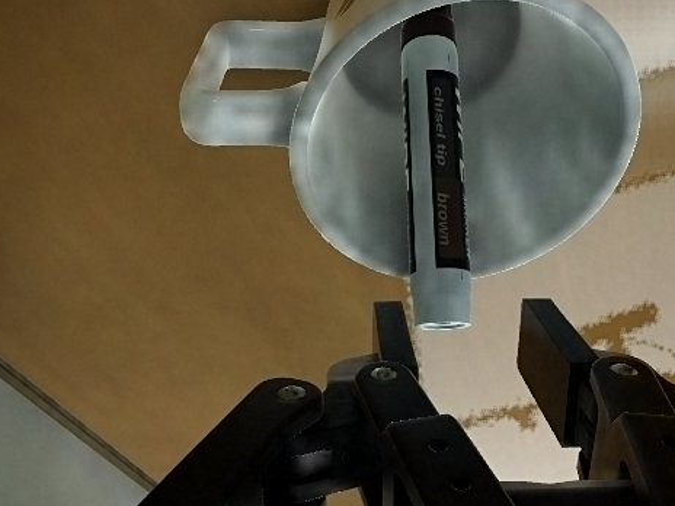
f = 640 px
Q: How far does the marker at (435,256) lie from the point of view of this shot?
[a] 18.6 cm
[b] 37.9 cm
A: [a] 18.6 cm
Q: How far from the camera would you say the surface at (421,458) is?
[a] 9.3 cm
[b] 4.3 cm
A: [a] 9.3 cm
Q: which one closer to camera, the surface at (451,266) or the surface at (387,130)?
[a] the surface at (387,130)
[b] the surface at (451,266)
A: [b] the surface at (451,266)
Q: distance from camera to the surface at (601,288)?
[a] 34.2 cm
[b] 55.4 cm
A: [a] 34.2 cm
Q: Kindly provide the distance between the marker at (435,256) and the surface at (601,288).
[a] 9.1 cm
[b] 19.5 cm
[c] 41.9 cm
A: [b] 19.5 cm
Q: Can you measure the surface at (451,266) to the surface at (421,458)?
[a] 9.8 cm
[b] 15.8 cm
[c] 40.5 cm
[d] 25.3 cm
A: [a] 9.8 cm
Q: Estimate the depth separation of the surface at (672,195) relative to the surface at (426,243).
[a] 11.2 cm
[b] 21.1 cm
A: [a] 11.2 cm
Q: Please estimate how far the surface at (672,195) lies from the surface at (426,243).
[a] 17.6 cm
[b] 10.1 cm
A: [a] 17.6 cm
